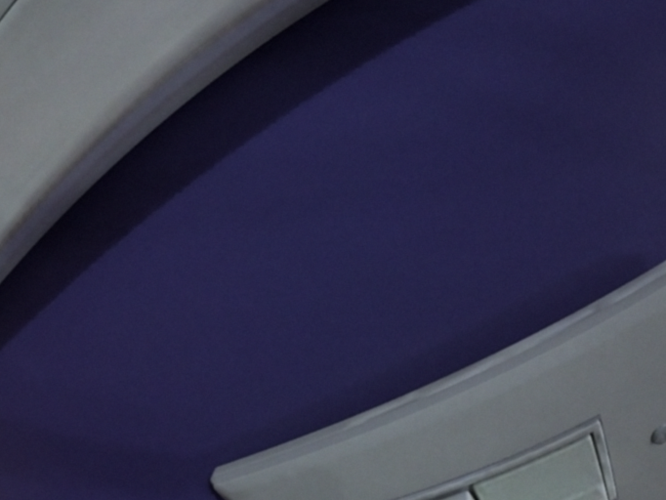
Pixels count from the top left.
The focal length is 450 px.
From the camera, how far is the spot at [512, 420] (meters)?
approx. 0.086 metres
i need the depth for the spot at [109, 377]
Report lengths in meters.
approx. 0.107 metres
Tell me how far it is between the spot at [109, 377] and the spot at [558, 368]. Report lengths in meters.
approx. 0.109 metres
What's the range from the camera to the spot at [387, 22] (meters)?
approx. 0.075 metres
Straight-line distance, the spot at [625, 156] to the spot at [512, 420] (meters)?
approx. 0.059 metres
How far does the camera sit from the spot at [558, 368] (meters)?
approx. 0.081 metres
For this image, determine the depth of the spot at [37, 483]. Report lengths in meters.
approx. 0.130 metres
How far does the spot at [606, 327] lie from the point of view of this shot (meters)?
approx. 0.078 metres
